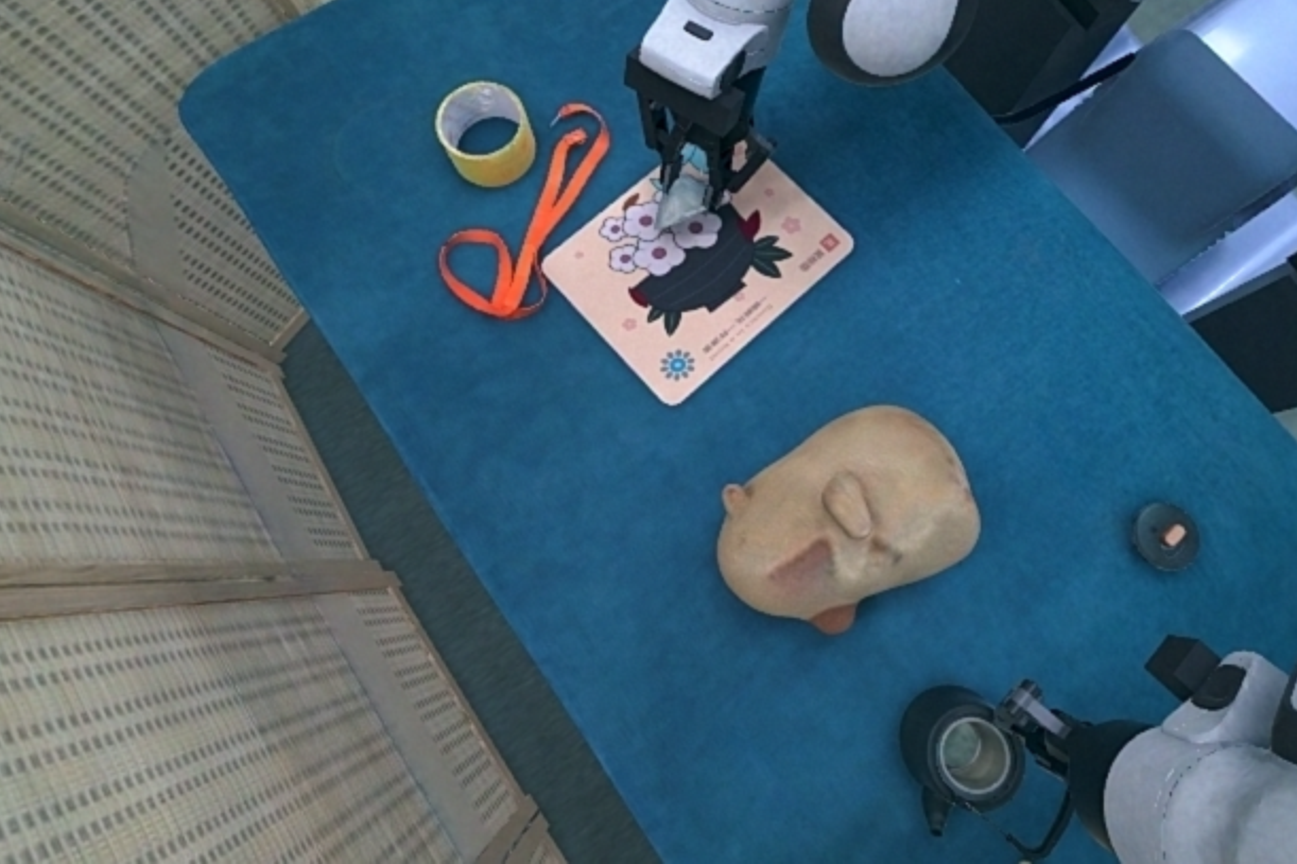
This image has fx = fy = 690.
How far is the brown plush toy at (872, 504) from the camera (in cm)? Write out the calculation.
True size ≈ 21.1 cm
Edges: (732, 590), (955, 454)
Size in pixels = √((955 − 732)² + (590 − 454)²) = 261 px
Distance from the camera = focal length × true size / size in pixels = 690 × 21.1 / 261 = 55.8 cm
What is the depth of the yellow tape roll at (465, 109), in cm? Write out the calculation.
True size ≈ 8.8 cm
Edges: (447, 153), (526, 114)
Size in pixels = √((526 − 447)² + (153 − 114)²) = 88 px
Distance from the camera = focal length × true size / size in pixels = 690 × 8.8 / 88 = 69.0 cm
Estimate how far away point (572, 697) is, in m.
0.618
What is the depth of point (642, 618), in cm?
63.4
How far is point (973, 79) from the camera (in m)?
0.966
